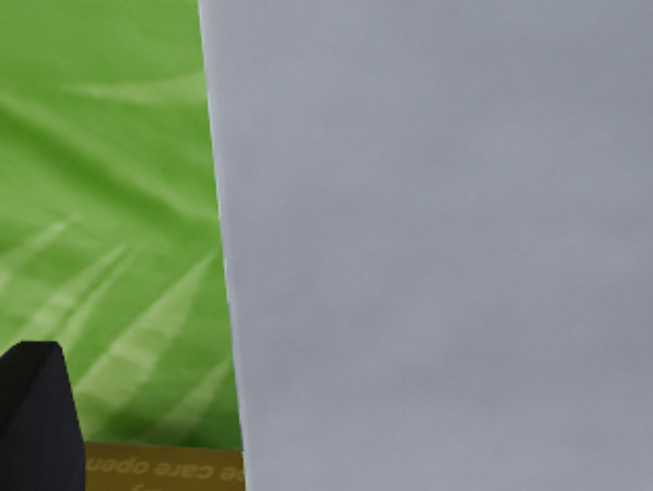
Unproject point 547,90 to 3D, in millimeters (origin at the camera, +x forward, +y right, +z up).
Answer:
(57, 10, 7)

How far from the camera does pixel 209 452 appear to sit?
8.13 inches

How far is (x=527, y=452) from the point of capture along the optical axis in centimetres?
7.2

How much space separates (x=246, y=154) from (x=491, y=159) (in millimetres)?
11

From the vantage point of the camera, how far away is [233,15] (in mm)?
55

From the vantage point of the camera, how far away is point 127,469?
21.0 cm

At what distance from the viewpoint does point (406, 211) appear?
6.2 cm

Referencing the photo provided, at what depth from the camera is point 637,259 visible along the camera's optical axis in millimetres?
63

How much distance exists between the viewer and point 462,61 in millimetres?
56

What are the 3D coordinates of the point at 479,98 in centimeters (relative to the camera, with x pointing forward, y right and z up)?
(5.7, 0.7, 0.6)

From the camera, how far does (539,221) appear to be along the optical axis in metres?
0.062

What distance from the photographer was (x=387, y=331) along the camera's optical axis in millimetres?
67

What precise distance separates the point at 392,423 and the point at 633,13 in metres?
0.028

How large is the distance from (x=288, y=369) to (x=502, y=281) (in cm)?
1.3

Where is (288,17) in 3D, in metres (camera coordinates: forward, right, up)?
(0.055, -0.002, 0.010)
